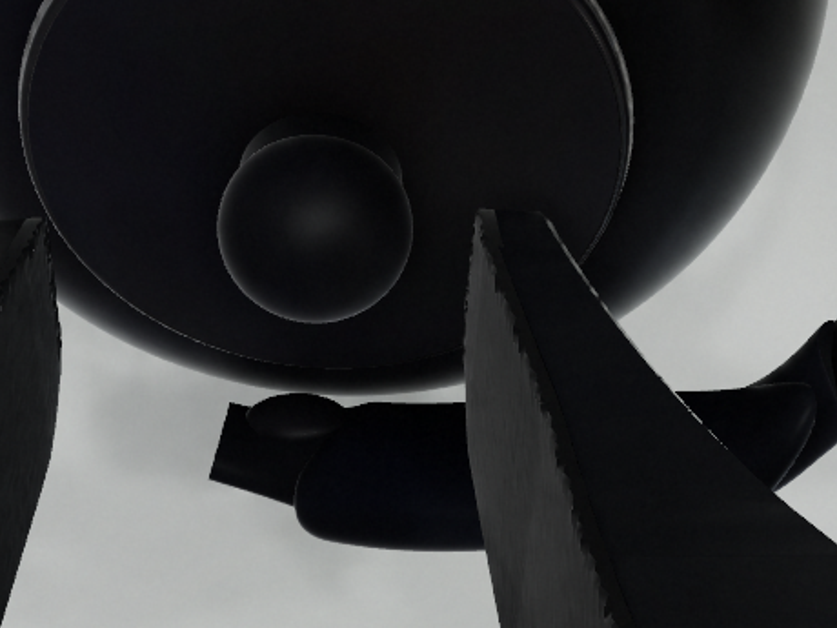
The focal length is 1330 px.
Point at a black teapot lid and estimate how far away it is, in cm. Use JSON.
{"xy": [250, 122], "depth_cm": 15.1}
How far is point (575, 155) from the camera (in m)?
0.154
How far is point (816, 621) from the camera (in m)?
0.071
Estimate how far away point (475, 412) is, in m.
0.123
